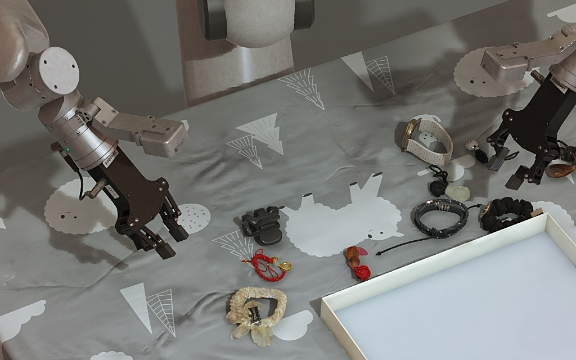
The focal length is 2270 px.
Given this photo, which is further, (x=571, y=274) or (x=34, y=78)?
(x=571, y=274)

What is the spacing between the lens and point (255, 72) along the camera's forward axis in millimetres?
3376

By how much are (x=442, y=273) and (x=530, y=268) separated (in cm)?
11.4

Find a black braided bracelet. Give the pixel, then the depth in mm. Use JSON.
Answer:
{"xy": [419, 212], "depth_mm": 2967}

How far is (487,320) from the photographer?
283.9cm

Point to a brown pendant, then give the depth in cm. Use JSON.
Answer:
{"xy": [558, 167], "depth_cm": 302.1}

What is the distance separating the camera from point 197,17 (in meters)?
3.378

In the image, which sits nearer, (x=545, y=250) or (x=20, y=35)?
(x=20, y=35)

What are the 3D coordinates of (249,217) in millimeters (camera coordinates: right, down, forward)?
(-50, 49, 2923)

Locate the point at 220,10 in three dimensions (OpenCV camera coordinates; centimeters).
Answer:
(-9.1, -23.0, 308.0)

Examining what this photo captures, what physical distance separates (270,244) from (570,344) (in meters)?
0.407

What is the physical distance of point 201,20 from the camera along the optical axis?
3.143 meters

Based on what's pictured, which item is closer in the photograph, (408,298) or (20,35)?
(20,35)

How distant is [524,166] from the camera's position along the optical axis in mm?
2816

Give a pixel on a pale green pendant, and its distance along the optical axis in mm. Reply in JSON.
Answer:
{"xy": [451, 191], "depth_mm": 2992}

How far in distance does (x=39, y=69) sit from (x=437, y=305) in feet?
1.966

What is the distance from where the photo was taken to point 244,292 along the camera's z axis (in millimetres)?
2847

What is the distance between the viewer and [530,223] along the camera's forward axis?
9.594ft

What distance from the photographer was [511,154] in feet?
9.964

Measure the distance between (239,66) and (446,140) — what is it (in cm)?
44.2

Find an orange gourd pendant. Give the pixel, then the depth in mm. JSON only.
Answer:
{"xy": [352, 254], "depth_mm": 2905}
